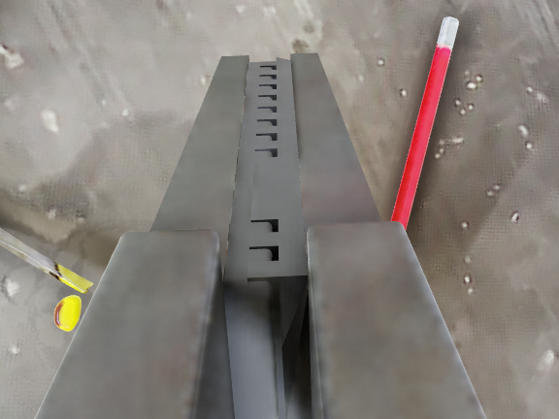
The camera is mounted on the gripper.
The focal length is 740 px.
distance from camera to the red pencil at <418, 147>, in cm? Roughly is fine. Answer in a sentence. Along the camera's viewing axis, the red pencil at <418, 147> is 30 centimetres out.
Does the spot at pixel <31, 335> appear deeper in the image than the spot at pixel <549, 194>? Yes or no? no
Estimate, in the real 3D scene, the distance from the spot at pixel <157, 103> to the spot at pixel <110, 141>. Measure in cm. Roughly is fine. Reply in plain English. Straight-line distance, the spot at pixel <157, 103> to the spot at pixel <110, 141>: 2 centimetres.
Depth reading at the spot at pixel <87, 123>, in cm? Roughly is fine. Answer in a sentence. The z-distance from the camera to the spot at pixel <87, 123> is 28 centimetres.
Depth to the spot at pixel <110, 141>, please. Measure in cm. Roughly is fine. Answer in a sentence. In this image, the depth of the spot at pixel <110, 141> is roughly 28 centimetres.
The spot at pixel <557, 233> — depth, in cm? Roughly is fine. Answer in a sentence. The spot at pixel <557, 233> appears at a camera distance of 32 centimetres.
